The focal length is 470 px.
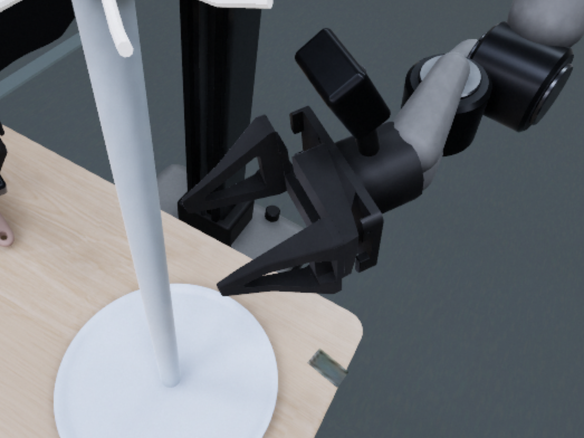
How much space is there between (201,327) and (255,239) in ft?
2.48

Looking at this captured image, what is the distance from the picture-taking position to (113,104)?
0.594 ft

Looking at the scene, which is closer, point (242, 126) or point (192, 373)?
point (192, 373)

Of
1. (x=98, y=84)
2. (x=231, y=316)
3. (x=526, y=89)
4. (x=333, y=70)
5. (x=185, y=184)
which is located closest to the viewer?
(x=98, y=84)

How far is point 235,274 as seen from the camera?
0.28 m

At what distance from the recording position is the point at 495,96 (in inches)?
13.48

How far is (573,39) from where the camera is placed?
1.072ft

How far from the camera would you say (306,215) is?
0.33m

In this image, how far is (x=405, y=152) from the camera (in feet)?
0.98

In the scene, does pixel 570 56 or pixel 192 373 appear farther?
pixel 192 373

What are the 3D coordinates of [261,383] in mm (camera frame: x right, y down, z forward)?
(-30, 166, 471)

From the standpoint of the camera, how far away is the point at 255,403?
0.46 meters

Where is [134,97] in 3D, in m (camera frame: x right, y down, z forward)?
(-0.060, -0.046, 0.182)

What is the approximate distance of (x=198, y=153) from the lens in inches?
40.81

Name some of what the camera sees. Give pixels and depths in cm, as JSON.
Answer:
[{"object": "white hook stand", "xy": [134, 382], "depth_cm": 45.3}]

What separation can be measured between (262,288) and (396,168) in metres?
0.11

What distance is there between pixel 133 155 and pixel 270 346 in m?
0.34

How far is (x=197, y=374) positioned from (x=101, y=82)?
0.36 m
